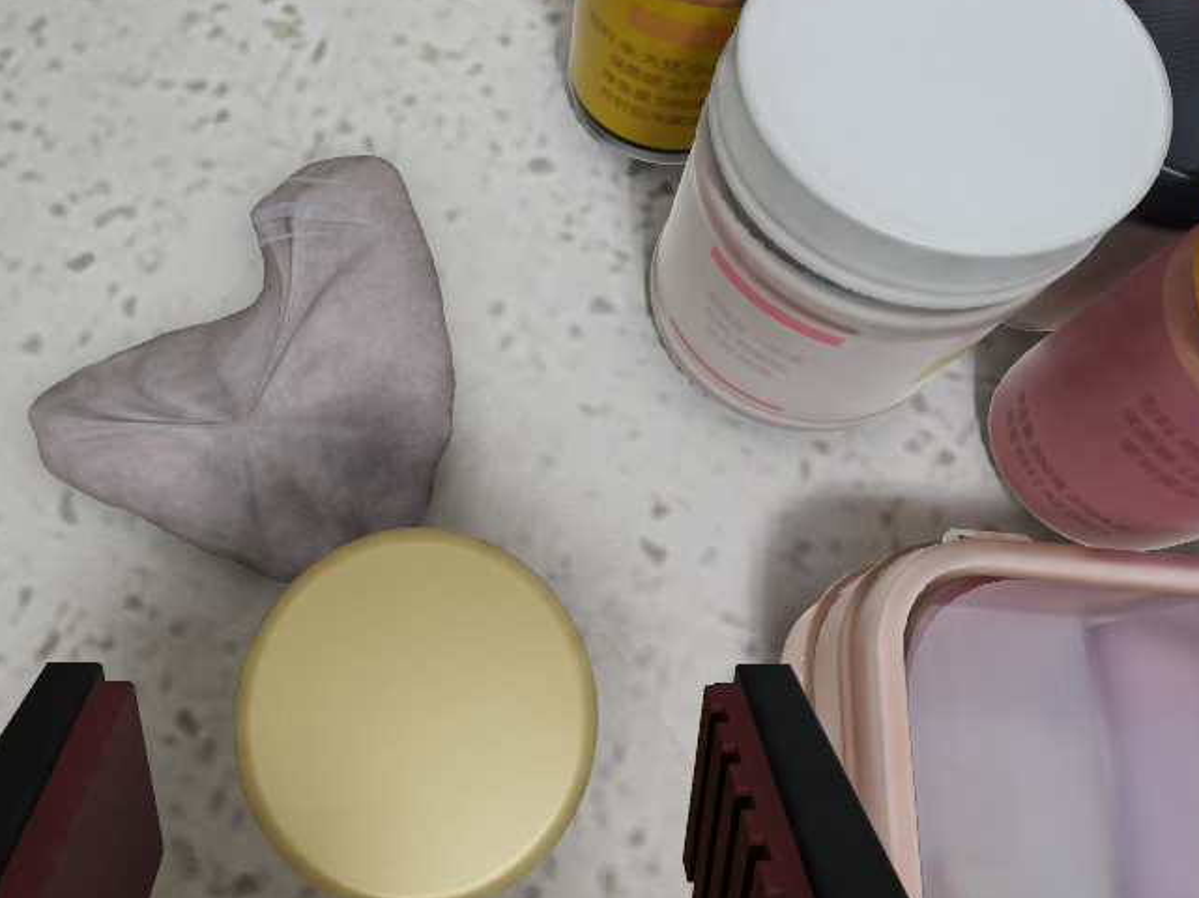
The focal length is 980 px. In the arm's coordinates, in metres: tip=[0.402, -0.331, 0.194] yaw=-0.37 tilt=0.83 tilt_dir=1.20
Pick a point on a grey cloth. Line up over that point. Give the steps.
Grey cloth: at (320, 461)
Spot straight below the gripper: (456, 764)
Error right in the picture ≈ -0.037 m
Error up in the picture ≈ 0.077 m
Picture right, in the arm's axes = (cos(yaw), sin(yaw)) = (cos(-0.37), sin(-0.37)) = (0.932, -0.362)
Picture up, in the arm's axes = (-sin(yaw), cos(yaw)) = (0.362, 0.932)
Move = error right × picture right + error up × picture up = -0.037 × (0.932, -0.362) + 0.077 × (0.362, 0.932) = (-0.007, 0.085) m
Goal = tip + move = (0.402, -0.331) + (-0.007, 0.085) = (0.395, -0.246) m
Length of the move = √((-0.007)² + 0.085²) = 0.085 m
Lined up to begin with (within 0.02 m)? 0.085 ≥ 0.02, so no
